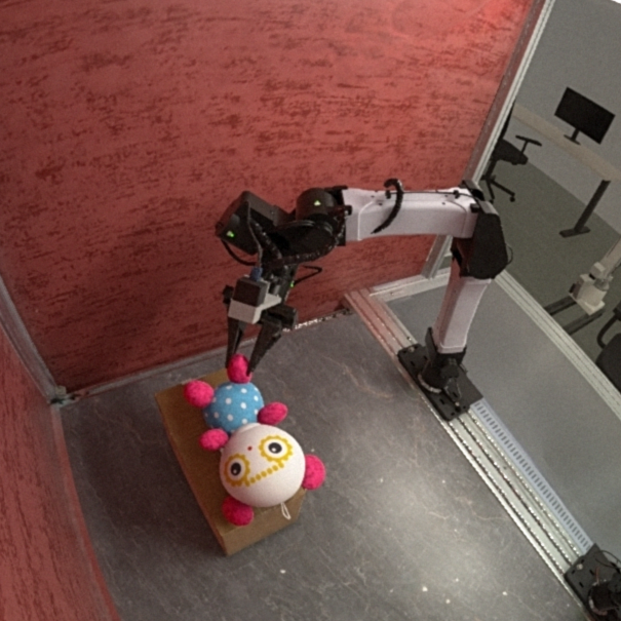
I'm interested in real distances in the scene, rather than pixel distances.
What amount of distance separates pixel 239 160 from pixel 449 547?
0.751 m

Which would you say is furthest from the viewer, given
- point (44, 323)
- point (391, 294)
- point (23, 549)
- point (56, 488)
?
point (391, 294)

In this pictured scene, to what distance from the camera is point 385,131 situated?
0.703 m

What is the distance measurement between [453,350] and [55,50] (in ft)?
2.589

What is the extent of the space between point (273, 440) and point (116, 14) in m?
0.558

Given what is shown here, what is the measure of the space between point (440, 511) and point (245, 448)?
0.427 m

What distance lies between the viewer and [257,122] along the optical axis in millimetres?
580

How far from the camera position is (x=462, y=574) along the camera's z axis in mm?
566

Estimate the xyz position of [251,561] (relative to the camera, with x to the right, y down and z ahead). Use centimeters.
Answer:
(-10.6, 39.9, 56.0)

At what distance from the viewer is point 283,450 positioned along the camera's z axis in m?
0.452

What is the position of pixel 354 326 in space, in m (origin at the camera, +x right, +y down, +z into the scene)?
(0.104, 0.039, 0.947)

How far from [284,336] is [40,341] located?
519 millimetres

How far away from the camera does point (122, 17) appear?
0.375 m

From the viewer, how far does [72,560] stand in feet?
1.533

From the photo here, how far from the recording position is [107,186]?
534mm

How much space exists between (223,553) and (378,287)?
74.5cm

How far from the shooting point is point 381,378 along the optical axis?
2.798ft

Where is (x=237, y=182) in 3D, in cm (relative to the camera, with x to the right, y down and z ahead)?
(-12.4, -21.2, 64.4)

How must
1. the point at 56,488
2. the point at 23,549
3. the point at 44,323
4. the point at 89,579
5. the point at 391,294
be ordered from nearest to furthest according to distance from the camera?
the point at 23,549
the point at 89,579
the point at 56,488
the point at 44,323
the point at 391,294

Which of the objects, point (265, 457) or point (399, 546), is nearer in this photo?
point (265, 457)

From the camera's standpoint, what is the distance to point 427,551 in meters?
0.596

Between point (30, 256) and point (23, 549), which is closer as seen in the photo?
point (23, 549)

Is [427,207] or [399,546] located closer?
[427,207]
